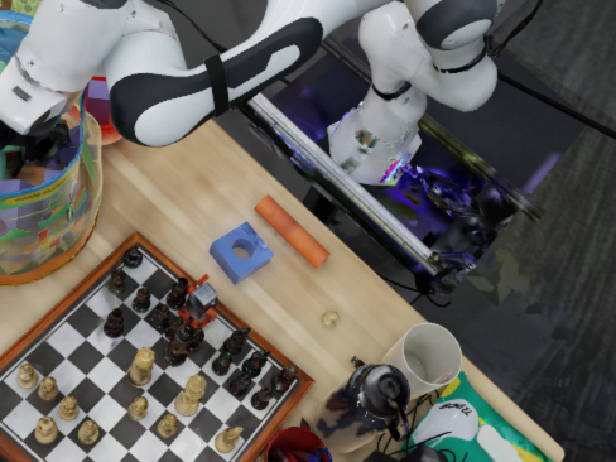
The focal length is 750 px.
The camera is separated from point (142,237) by 1.21m.
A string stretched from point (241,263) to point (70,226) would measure 0.28m.
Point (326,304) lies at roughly 1.27m from the camera.
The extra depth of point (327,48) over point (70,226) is 0.61m.
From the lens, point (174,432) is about 1.08m away.
